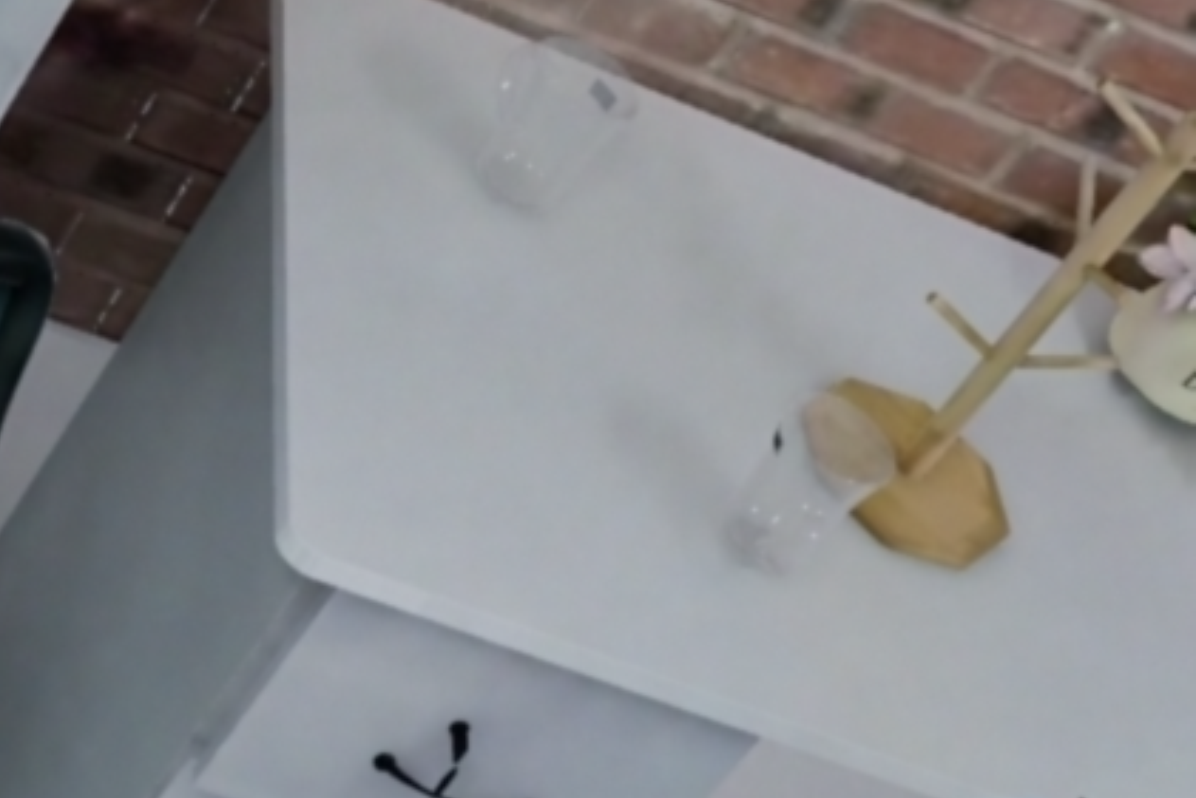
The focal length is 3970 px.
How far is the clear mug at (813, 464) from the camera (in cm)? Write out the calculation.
Real size ≈ 12.2 cm
Opposite edges: (730, 549), (864, 414)
Size in the image = √((864 - 730)² + (549 - 414)²) = 190 px
Distance = focal length · real size / size in the image = 3970 · 12.2 / 190 = 254.9 cm
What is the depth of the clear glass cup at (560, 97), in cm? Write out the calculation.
Real size ≈ 11.9 cm
Opposite edges: (483, 181), (604, 51)
Size in the image = √((604 - 483)² + (181 - 51)²) = 178 px
Distance = focal length · real size / size in the image = 3970 · 11.9 / 178 = 265.4 cm
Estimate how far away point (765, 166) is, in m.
2.90
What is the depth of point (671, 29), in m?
2.87
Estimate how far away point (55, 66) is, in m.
2.87
